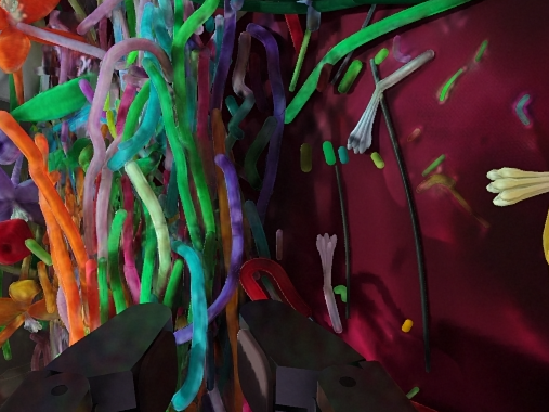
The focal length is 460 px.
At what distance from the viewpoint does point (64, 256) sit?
0.787 feet

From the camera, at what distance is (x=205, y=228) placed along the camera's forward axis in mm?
245

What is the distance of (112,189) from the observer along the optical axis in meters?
0.28

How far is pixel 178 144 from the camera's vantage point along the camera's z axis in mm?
214

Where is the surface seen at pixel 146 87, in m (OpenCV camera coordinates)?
(-0.068, -0.062, 0.242)

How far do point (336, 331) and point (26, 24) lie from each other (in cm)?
28.2

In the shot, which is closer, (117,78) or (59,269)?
(59,269)

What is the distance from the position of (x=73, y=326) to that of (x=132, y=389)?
110mm

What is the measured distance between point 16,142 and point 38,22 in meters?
0.32

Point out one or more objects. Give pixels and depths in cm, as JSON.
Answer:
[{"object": "orange flower", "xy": [10, 59], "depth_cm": 28.4}, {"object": "short turquoise strand", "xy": [200, 327], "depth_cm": 20.0}]

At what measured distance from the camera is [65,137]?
1.123 ft

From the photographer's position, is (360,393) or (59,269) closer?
(360,393)

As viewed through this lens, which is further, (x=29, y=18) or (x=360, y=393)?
(x=29, y=18)

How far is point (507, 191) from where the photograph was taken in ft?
0.50

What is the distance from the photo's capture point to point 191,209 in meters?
0.22

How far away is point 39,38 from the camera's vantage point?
31.3 cm

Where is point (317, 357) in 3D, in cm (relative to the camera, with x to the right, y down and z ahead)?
(1.4, 5.0, 15.0)

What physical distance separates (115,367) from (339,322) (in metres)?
0.14
